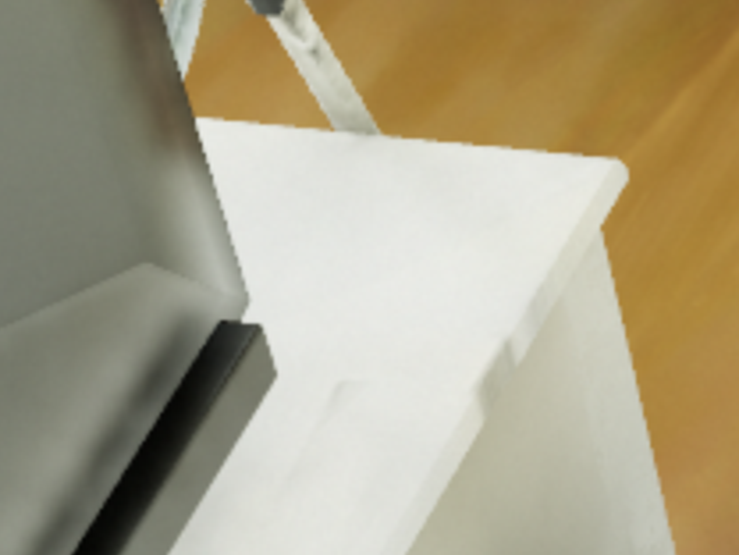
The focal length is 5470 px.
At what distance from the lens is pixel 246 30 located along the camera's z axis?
143.89 inches

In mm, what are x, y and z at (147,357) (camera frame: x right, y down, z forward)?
(-89, 32, 2188)

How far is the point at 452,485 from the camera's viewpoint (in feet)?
7.59

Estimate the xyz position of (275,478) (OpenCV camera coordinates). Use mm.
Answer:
(-39, 84, 2287)

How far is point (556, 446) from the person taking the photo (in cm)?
240.8

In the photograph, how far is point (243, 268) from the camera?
2406 mm

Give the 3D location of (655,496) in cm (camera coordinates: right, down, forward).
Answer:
(13.1, 10.0, 251.6)

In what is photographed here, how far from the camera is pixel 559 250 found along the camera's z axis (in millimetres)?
2369

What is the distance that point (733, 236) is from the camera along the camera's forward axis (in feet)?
11.06

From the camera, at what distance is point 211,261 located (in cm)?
226.3

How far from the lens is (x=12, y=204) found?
80.04 inches

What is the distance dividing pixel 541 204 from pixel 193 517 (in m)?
0.23

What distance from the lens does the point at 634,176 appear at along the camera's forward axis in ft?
11.29
